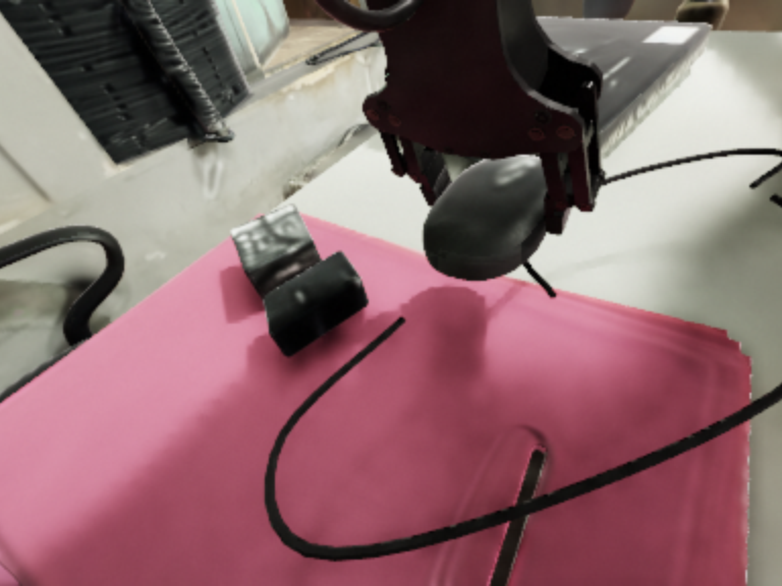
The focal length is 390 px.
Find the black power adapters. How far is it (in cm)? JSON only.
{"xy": [326, 289], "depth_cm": 23.8}
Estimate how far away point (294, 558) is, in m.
0.170
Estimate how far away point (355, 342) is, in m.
0.249
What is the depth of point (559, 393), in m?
0.208
